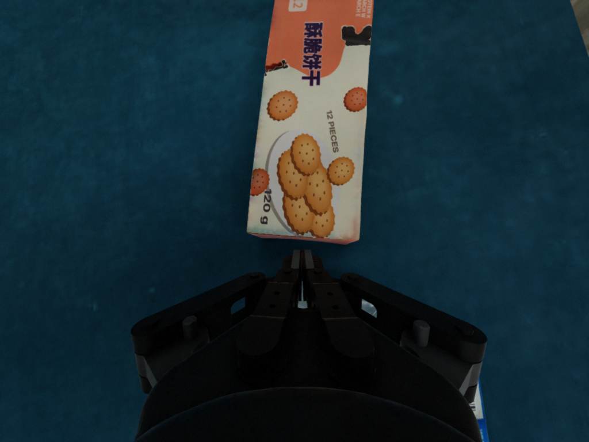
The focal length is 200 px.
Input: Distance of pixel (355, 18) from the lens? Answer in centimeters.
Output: Estimated at 17 centimeters.
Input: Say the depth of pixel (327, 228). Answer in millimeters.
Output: Looks like 150 millimeters.
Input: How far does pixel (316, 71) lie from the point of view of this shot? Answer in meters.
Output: It's roughly 0.17 meters from the lens.
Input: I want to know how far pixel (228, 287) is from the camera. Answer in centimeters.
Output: I'd say 10 centimeters.
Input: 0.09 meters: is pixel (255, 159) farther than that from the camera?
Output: Yes.
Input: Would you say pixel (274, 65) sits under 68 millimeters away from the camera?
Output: No.
